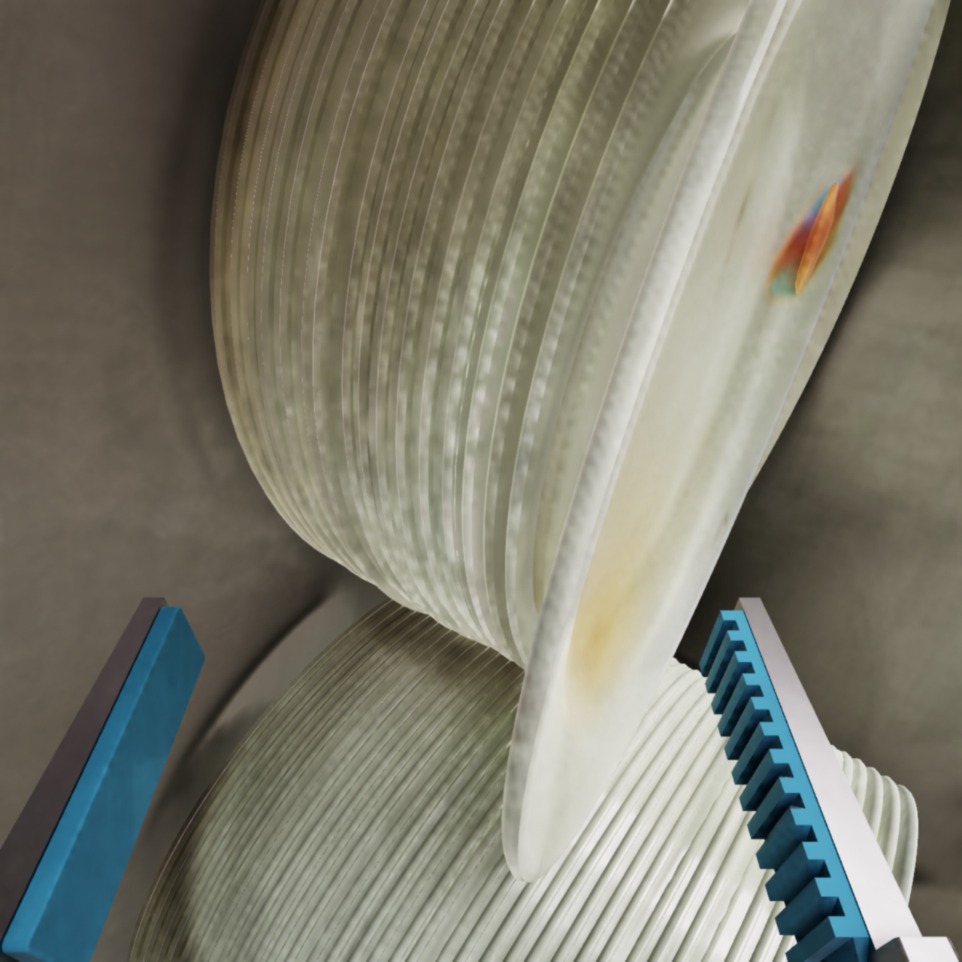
which closer to hand, the surface at [685, 307] or the surface at [431, 402] ... the surface at [431, 402]
fingertips → the surface at [724, 250] ... 11.1 cm
